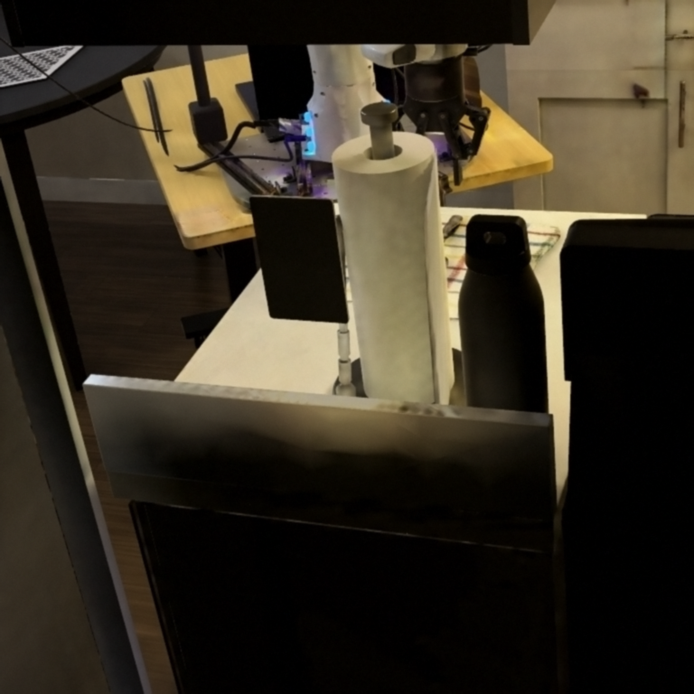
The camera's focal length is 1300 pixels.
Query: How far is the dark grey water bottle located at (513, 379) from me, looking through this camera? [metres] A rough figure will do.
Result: From the lens, the dark grey water bottle located at (513, 379) is about 1.2 m away.
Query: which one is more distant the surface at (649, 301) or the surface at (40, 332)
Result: Of the surface at (649, 301) and the surface at (40, 332), the one sitting further away is the surface at (40, 332).
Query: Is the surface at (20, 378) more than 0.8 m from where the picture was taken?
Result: yep
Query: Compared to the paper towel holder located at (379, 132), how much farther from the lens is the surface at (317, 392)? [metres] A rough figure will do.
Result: The camera's distance to the surface at (317, 392) is greater than its distance to the paper towel holder located at (379, 132) by 0.2 m.
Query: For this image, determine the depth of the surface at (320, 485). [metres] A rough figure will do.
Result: The picture puts the surface at (320, 485) at a depth of 1.3 m.
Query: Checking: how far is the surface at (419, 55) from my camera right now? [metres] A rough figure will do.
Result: The depth of the surface at (419, 55) is 1.6 m.
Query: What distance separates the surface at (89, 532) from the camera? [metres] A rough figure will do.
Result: The surface at (89, 532) sits 1.5 m from the camera.
